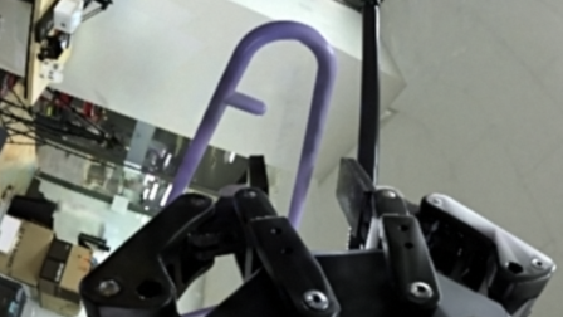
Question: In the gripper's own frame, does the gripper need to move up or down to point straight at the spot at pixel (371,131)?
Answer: down

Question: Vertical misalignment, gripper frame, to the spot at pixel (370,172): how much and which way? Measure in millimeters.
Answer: 65 mm down

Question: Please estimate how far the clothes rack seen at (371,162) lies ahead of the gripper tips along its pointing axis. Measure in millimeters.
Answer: about 140 mm

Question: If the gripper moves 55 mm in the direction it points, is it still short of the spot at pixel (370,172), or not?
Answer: yes

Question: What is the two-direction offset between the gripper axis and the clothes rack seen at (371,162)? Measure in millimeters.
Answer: 93 mm to the right, 58 mm down

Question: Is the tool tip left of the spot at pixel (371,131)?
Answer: yes

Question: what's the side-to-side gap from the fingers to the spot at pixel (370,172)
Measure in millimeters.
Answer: 90 mm to the right

